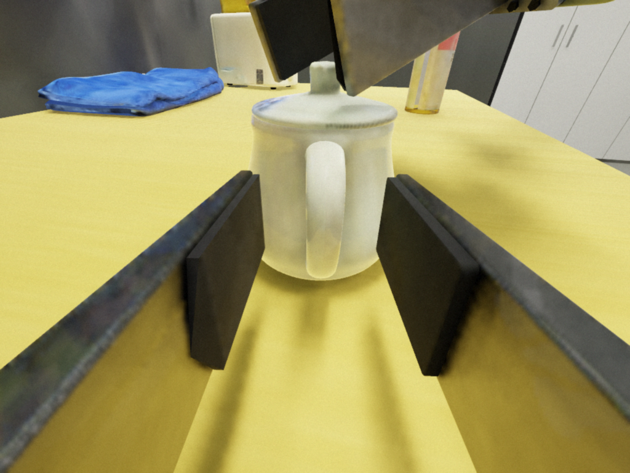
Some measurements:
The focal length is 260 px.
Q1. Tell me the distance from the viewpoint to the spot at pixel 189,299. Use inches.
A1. 1.7

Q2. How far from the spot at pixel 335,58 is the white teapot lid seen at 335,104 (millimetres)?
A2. 16

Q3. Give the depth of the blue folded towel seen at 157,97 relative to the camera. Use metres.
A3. 0.438

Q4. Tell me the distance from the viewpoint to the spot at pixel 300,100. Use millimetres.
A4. 105

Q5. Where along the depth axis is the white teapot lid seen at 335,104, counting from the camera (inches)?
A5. 4.0

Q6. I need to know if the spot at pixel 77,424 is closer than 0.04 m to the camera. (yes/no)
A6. Yes

